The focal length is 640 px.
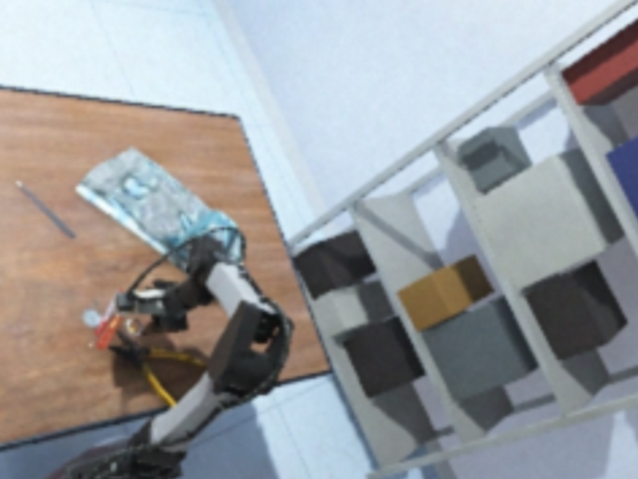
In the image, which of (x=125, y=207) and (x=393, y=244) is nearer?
(x=125, y=207)

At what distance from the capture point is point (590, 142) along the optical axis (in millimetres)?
1843

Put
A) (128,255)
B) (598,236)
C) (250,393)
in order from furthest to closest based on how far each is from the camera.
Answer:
(598,236), (128,255), (250,393)

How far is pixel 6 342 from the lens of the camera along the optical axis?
114.1cm

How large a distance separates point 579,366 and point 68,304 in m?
1.664

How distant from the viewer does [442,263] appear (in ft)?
8.662

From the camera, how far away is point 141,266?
55.03 inches

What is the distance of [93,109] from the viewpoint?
1511 millimetres

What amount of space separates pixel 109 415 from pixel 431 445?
6.481 feet

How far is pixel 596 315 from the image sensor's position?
196.4 cm

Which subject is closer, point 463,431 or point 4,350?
point 4,350

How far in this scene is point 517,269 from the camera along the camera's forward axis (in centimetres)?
205.9

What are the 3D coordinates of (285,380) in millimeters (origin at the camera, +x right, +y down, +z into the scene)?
(-78, 337, 1504)

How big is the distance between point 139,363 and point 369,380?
147.5 cm

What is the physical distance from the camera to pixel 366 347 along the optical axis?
2.574 m

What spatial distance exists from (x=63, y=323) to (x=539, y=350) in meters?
1.436

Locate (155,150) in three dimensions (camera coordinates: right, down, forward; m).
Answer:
(-0.386, -0.206, 1.576)

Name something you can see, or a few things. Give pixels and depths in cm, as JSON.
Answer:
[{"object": "yellow handled pliers", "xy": [131, 358], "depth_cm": 125.5}]
